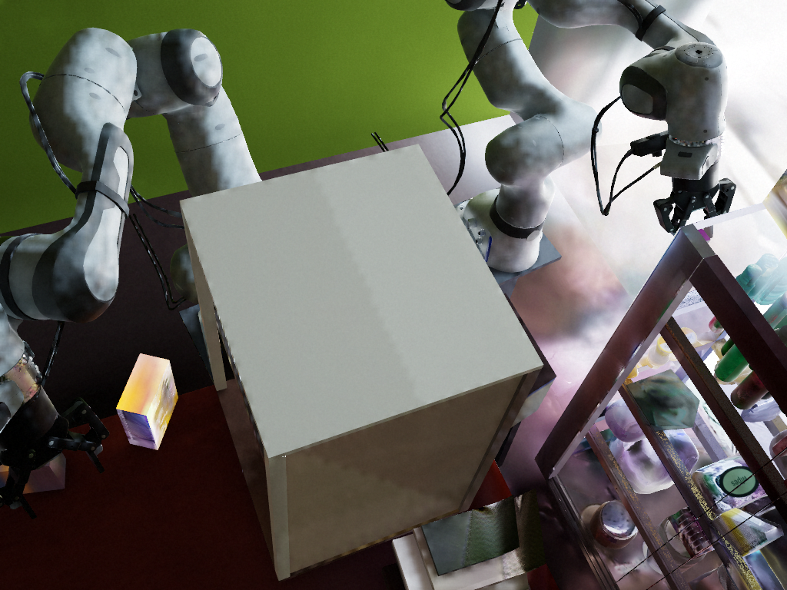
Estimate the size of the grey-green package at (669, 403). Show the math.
Physical size ~ 11.8 cm
Edges: (652, 375), (684, 428)
Size in the image = sqrt((684 - 652)**2 + (428 - 375)**2) = 62 px
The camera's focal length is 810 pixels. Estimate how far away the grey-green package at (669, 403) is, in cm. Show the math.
Distance from the camera = focal length * physical size / size in the image = 810 * 11.8 / 62 = 154.2 cm
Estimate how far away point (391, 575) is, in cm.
109.5
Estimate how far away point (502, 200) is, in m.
1.671
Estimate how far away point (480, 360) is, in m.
0.788
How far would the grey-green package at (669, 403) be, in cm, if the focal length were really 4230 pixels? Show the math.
Distance from the camera = focal length * physical size / size in the image = 4230 * 11.8 / 62 = 805.1 cm
